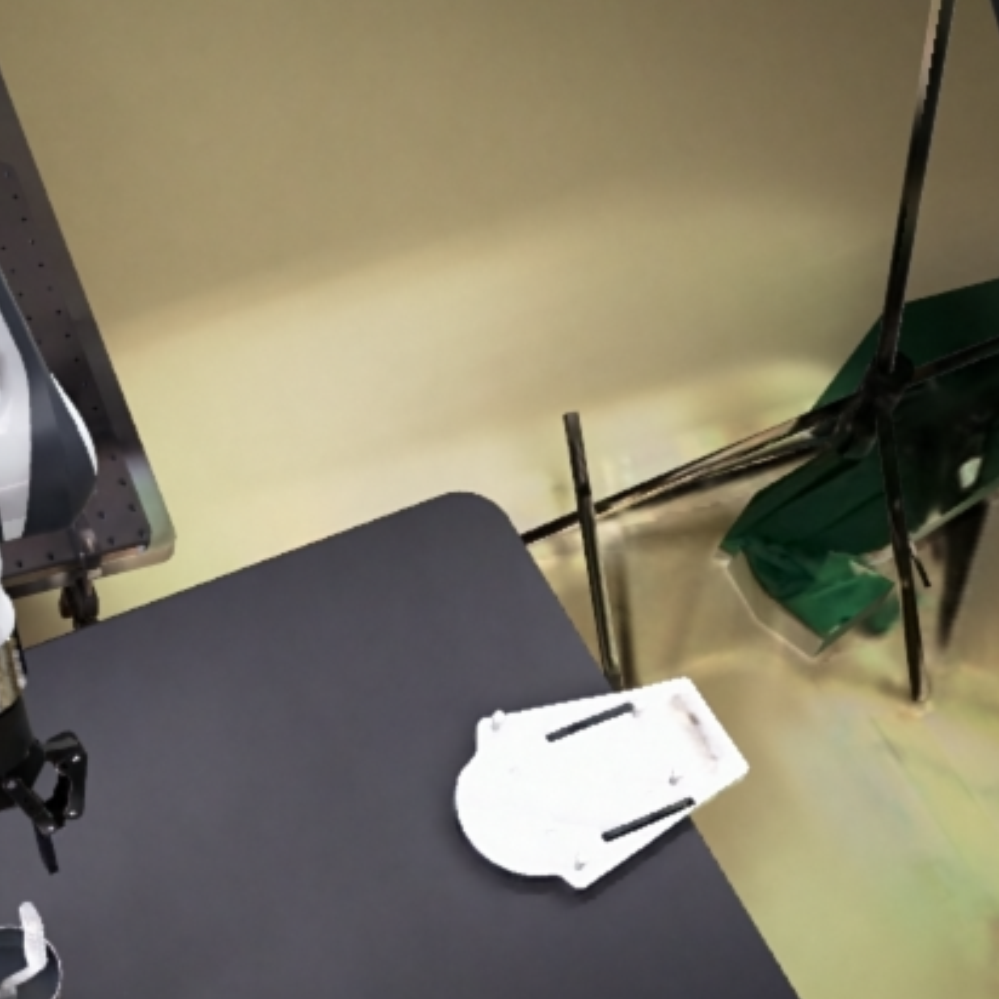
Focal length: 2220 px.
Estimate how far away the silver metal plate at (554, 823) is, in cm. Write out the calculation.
Real size ≈ 16.9 cm
Edges: (540, 708), (638, 853)
Size in the image = √((638 − 540)² + (853 − 708)²) = 175 px
Depth = focal length × real size ÷ size in the image = 2220 × 16.9 ÷ 175 = 214.4 cm
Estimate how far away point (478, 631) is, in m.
2.164
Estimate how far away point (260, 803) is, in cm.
206.0
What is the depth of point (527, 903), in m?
2.042
